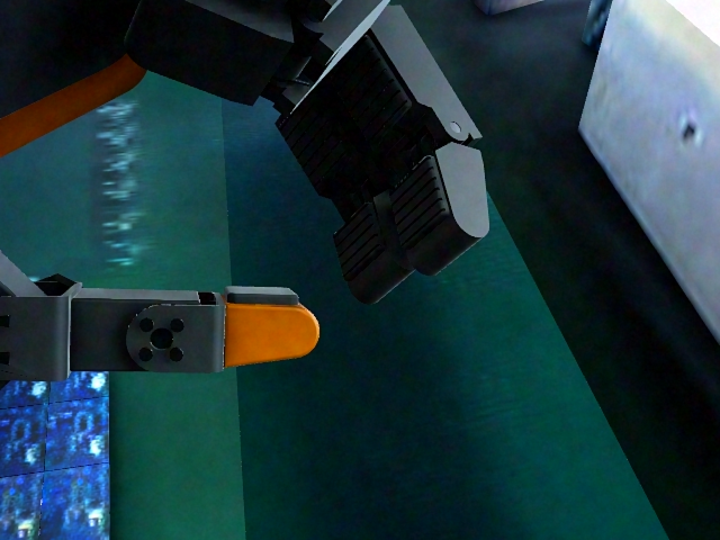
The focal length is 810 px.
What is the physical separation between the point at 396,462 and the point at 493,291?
0.495 feet

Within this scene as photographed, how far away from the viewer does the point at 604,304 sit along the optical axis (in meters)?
0.497

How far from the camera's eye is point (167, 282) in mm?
481

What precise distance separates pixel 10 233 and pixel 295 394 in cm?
22.5

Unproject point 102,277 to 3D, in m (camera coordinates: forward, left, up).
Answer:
(0.481, 0.153, -0.004)

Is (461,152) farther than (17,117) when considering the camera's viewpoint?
Yes

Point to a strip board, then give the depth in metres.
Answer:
[64, 441], 0.367 metres

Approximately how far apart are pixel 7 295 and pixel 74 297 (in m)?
0.017

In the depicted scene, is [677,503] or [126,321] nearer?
[126,321]

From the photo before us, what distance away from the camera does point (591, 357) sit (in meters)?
0.458

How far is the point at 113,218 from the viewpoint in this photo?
529mm

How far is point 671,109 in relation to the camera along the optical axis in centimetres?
52.7

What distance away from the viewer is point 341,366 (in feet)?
1.434

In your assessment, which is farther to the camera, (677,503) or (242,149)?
(242,149)

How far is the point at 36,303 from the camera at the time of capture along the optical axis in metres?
0.215

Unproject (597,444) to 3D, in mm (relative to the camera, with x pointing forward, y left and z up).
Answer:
(407, -120, -88)

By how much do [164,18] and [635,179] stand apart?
1.552 feet

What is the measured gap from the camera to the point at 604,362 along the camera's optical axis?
17.92 inches
